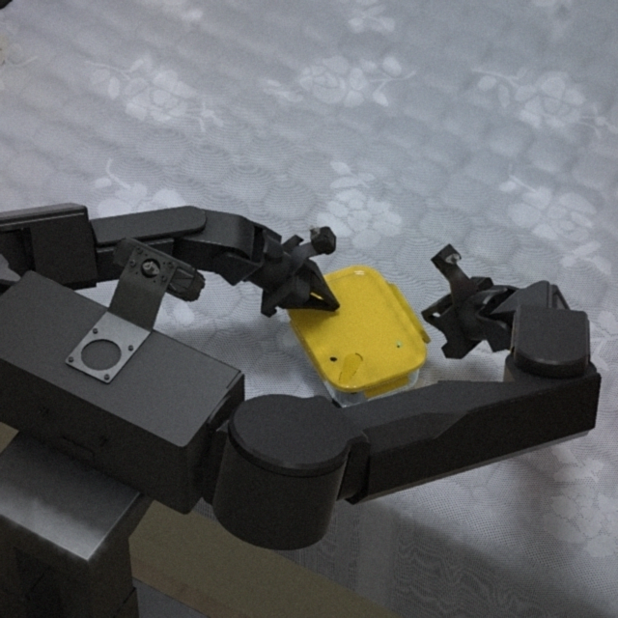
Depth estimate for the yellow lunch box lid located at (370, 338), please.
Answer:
Maybe 2.5m.
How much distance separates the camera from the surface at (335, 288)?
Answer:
2.5m.
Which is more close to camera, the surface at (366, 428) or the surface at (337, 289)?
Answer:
I'd say the surface at (366, 428).
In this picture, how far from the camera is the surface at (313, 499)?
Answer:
It's about 1.8m away.
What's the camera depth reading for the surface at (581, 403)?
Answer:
The surface at (581, 403) sits about 2.0m away.
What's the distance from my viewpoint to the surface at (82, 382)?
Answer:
Approximately 1.8m.
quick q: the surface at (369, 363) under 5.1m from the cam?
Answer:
Yes
